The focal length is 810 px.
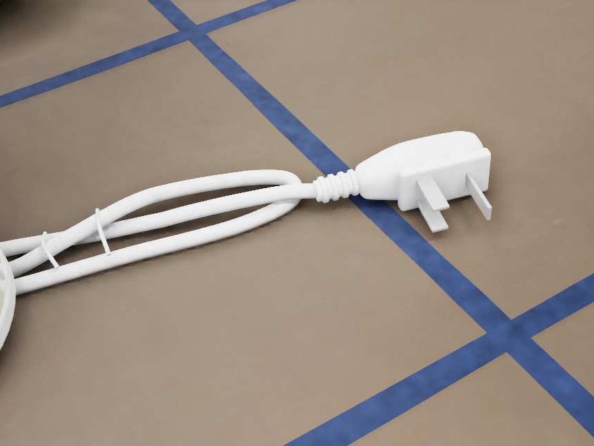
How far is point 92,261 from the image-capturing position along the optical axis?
0.984 ft

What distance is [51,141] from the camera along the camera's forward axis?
36.7 centimetres

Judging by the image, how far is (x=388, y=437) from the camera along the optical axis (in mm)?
246

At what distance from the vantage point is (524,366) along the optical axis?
261 mm

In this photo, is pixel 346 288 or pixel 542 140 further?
pixel 542 140

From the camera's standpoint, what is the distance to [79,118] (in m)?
0.378

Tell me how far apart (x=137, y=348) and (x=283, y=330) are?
0.164ft

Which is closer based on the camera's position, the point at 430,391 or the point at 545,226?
the point at 430,391

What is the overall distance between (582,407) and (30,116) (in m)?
0.272

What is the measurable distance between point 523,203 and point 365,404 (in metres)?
0.111

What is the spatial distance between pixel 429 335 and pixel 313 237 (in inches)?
2.45

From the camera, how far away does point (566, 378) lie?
0.257m

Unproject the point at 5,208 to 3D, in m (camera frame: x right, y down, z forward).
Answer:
(-0.121, -0.006, 0.335)

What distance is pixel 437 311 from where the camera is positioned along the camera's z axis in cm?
28.0

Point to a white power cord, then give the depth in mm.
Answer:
(189,189), 321 mm

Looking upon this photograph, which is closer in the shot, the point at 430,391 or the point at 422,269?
the point at 430,391

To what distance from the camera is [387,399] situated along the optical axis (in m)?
0.255

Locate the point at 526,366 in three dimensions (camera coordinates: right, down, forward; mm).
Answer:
(73, 46, 261)
